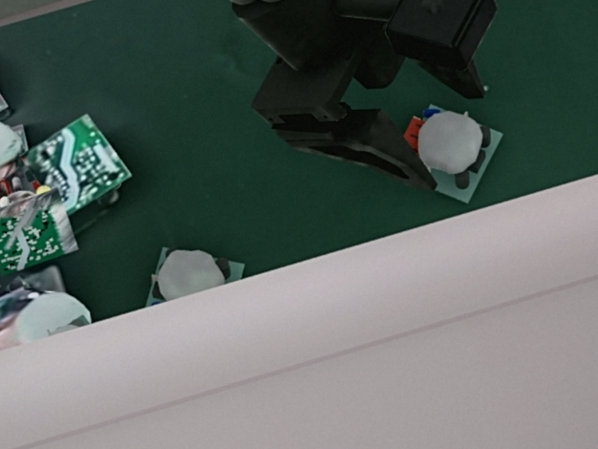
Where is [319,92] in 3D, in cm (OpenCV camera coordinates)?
(1.0, -6.7, 169.2)

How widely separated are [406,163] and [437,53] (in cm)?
10.5

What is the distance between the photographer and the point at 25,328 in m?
1.756

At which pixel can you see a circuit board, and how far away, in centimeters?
(458,141), 178.1 centimeters

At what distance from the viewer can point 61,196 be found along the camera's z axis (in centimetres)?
178.3

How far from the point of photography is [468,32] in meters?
1.637

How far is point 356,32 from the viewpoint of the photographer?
1698 mm

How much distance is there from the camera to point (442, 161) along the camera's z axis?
1.778m

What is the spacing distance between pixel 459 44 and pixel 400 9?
0.039 m

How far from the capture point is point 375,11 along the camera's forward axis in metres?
1.668

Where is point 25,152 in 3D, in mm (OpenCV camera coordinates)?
(-147, -39, 1795)

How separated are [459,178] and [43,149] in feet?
0.733

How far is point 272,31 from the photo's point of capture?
169.1 centimetres

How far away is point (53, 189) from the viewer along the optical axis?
1.761m
